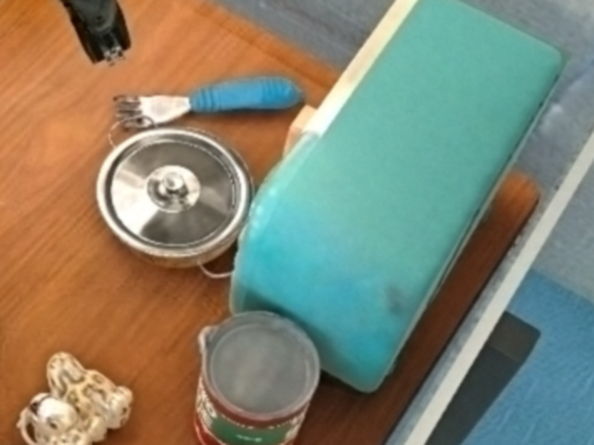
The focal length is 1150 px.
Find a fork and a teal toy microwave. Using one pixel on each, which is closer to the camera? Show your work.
Fork: pixel (235, 92), depth ≈ 79.9 cm
Teal toy microwave: pixel (445, 134), depth ≈ 62.1 cm
Depths: 62.1 < 79.9
Closer to the camera: teal toy microwave
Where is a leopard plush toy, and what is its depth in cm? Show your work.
Pixel: (84, 398)
Opposite edges: (33, 399), (102, 439)
Size in the image = √((102 − 33)² + (439 − 399)²) = 80 px
True size ≈ 4.7 cm
Depth = focal length × true size ÷ size in the image = 1150 × 4.7 ÷ 80 = 67.6 cm
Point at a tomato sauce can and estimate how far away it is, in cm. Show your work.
Pixel: (271, 357)
Opposite edges: (199, 387), (314, 390)
Size in the image = √((314 − 199)² + (390 − 387)²) = 115 px
True size ≈ 6.4 cm
Depth = focal length × true size ÷ size in the image = 1150 × 6.4 ÷ 115 = 64.0 cm
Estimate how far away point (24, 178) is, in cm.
78.0
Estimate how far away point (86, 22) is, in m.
0.604
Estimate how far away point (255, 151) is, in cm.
79.8
